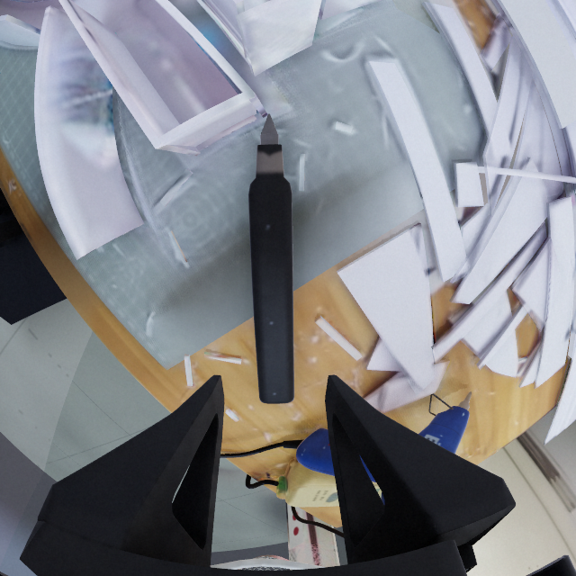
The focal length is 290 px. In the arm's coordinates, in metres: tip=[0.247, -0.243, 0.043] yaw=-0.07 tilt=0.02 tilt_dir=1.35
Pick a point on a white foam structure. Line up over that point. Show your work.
White foam structure: pixel (144, 67)
Spot straight below the gripper: (273, 320)
Gap right in the picture ≈ -0.071 m
Gap up in the picture ≈ 0.140 m
Picture right, in the arm's axes = (cos(yaw), sin(yaw)) = (cos(-0.07), sin(-0.07)) = (0.998, -0.070)
Picture up, in the arm's axes = (-sin(yaw), cos(yaw)) = (0.070, 0.998)
Move = gap right × picture right + gap up × picture up = -0.071 × (0.998, -0.070) + 0.140 × (0.070, 0.998) = (-0.061, 0.145) m
New position = tip + move = (0.247, -0.243) + (-0.061, 0.145) = (0.186, -0.098) m
Distance to move = √((-0.061)² + 0.145²) = 0.157 m
Already lined up (within 0.02 m)? 0.157 ≥ 0.02, so no
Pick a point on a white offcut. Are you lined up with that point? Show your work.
White offcut: pixel (521, 208)
Spot straight below the gripper: (273, 320)
Gap right in the picture ≈ 0.162 m
Gap up in the picture ≈ 0.074 m
Picture right, in the arm's axes = (cos(yaw), sin(yaw)) = (cos(-0.07), sin(-0.07)) = (0.998, -0.070)
Picture up, in the arm's axes = (-sin(yaw), cos(yaw)) = (0.070, 0.998)
Move = gap right × picture right + gap up × picture up = 0.162 × (0.998, -0.070) + 0.074 × (0.070, 0.998) = (0.167, 0.063) m
New position = tip + move = (0.247, -0.243) + (0.167, 0.063) = (0.414, -0.180) m
Distance to move = √(0.167² + 0.063²) = 0.178 m
Lined up (within 0.02 m)? 0.178 ≥ 0.02, so no
